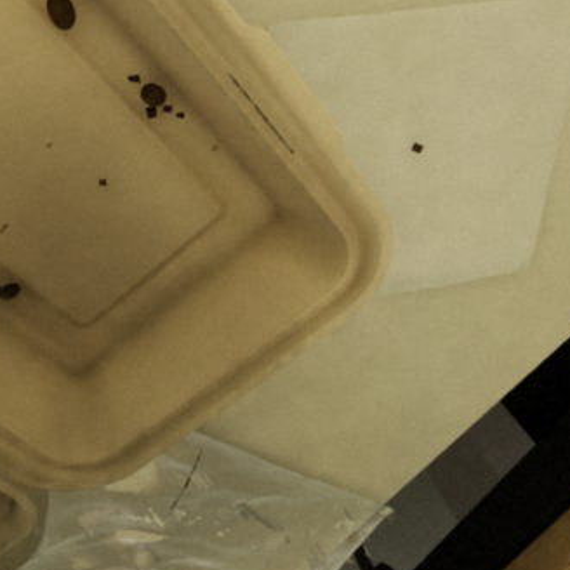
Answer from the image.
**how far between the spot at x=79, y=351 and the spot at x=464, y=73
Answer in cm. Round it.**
19

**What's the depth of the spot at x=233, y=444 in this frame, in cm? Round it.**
33

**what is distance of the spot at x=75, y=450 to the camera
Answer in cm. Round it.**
25

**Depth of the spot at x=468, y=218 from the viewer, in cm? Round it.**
29

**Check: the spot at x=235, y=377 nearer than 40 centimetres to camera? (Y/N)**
Y

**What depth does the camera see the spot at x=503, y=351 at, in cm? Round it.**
35

